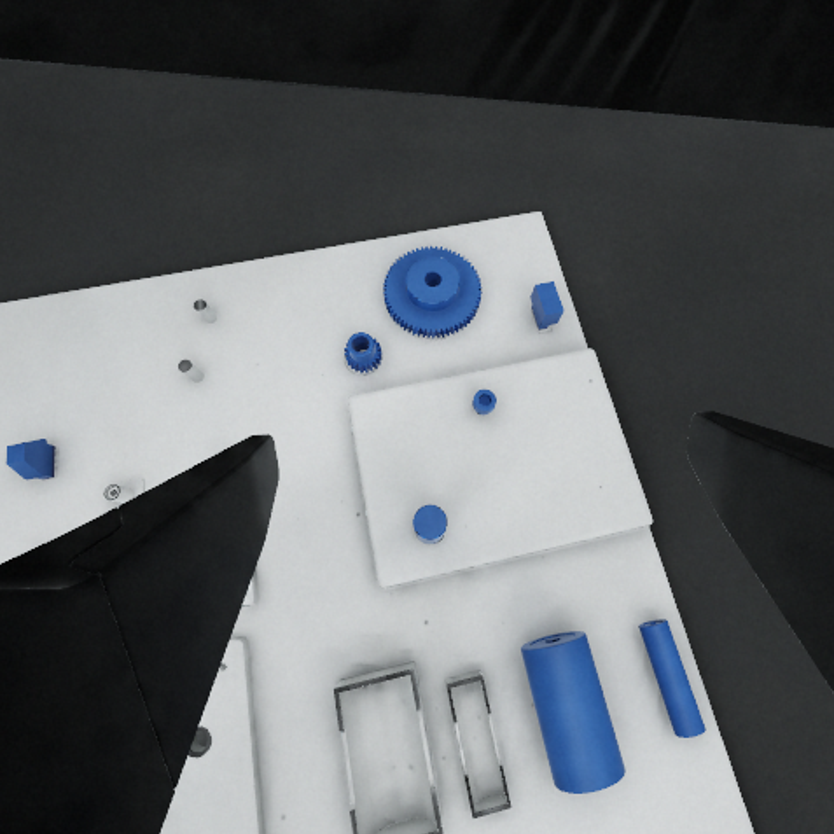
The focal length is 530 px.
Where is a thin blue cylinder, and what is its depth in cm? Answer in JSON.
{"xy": [661, 633], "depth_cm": 26.8}
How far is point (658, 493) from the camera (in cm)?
31.3
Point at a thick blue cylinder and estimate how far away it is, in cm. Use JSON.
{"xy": [576, 691], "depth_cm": 24.2}
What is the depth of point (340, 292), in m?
0.348
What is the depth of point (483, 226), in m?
0.369
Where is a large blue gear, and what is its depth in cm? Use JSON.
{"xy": [418, 303], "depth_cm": 32.9}
